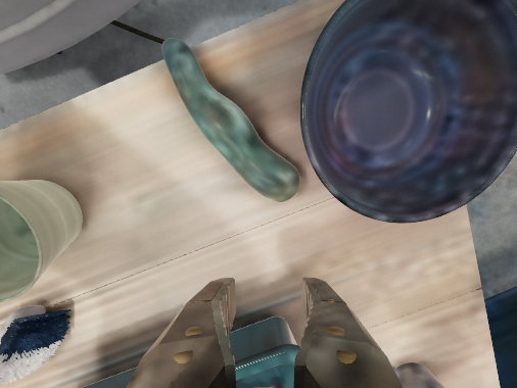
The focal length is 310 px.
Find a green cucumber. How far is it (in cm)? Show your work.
Pixel: (279, 187)
Edges: (161, 51), (291, 198)
Span in the image = √((291 − 161)² + (198 − 51)²) = 196 px
Real span ≈ 14.2 cm
Distance from the camera = focal length × real span ÷ span in the image = 310 × 14.2 ÷ 196 = 22.5 cm
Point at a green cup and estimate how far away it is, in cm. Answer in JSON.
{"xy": [3, 224], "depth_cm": 26.0}
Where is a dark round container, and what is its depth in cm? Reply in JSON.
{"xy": [439, 81], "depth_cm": 23.8}
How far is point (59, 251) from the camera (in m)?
0.238
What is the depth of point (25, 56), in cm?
53.8
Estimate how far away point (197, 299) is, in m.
0.151
